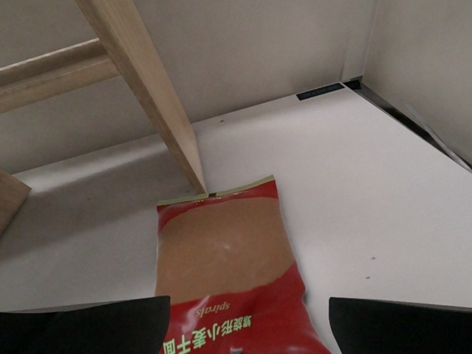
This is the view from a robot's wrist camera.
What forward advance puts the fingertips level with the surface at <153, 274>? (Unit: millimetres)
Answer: About 149 millimetres.
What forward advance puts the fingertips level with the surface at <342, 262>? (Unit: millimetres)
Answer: About 121 millimetres.
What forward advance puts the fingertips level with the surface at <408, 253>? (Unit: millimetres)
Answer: About 116 millimetres.
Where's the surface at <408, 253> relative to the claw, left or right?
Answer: Right.
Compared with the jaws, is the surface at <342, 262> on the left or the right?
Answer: Right.
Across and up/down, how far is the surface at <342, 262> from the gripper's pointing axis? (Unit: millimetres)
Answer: 111 millimetres right, 80 millimetres down.
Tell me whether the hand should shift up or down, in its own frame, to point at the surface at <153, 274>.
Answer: Down.
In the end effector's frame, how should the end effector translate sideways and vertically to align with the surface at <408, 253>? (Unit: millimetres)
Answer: 177 millimetres right, 66 millimetres down.
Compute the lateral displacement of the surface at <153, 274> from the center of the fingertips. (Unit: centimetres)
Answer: 11 centimetres left.
